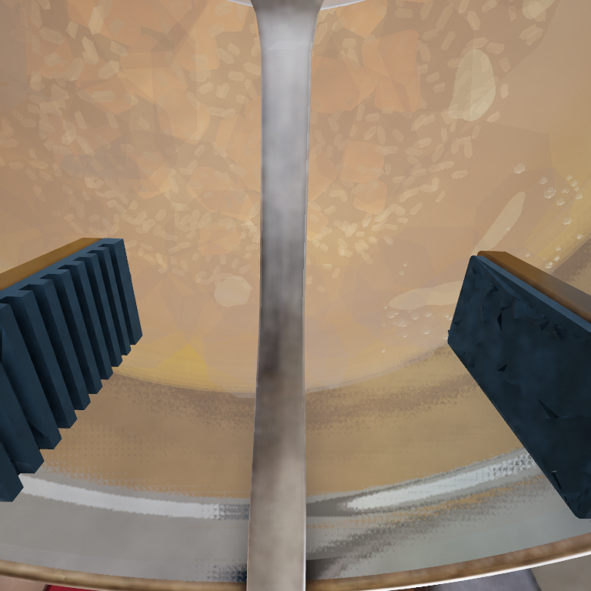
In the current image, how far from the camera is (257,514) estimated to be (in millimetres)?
100

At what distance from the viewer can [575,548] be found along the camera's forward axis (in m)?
0.092

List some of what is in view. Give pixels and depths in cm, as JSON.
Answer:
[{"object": "grey metal ladle", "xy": [282, 499], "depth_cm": 9.8}]

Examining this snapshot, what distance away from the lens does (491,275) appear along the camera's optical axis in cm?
6.1

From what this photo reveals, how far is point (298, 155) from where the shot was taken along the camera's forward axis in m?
0.081

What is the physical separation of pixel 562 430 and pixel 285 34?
9.1 cm

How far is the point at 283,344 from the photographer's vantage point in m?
0.090

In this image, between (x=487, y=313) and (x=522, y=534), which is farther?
(x=522, y=534)

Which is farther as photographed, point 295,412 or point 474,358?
point 295,412

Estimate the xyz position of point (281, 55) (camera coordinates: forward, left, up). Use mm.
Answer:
(75, 3, 55)

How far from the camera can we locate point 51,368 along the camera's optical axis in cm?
4.9

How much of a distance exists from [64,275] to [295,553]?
10.4cm

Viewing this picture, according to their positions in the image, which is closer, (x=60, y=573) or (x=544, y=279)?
(x=544, y=279)

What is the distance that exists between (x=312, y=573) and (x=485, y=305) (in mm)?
112

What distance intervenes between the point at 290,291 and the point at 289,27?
6.1 centimetres

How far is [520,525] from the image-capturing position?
0.102m

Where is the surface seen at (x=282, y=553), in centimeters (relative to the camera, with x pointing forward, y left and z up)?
(10.1, 0.4, -8.0)

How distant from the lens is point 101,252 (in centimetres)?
6.1
